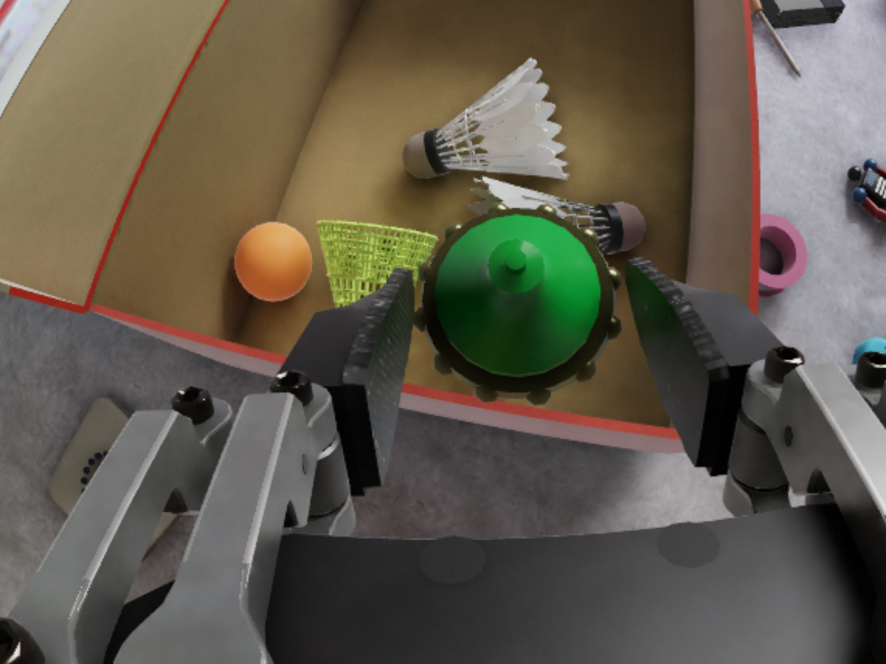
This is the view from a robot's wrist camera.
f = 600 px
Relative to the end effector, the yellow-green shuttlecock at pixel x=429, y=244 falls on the left.
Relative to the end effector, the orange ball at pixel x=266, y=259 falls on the left.
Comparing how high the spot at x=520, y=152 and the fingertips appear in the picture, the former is higher.
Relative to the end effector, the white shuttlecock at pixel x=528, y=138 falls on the right.
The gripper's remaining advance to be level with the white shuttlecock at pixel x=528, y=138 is 142 millimeters.
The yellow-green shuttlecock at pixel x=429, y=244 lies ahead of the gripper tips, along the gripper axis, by 128 millimeters.
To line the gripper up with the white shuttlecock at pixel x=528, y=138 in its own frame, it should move 12 millimeters right and 16 millimeters up.
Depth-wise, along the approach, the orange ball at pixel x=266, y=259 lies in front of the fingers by 125 millimeters.
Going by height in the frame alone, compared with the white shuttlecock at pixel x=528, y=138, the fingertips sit lower.
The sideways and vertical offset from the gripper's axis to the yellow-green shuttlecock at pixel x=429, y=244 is 32 millimeters left and 30 millimeters down.
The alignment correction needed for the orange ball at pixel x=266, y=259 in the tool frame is 110 millimeters left and 38 millimeters down.
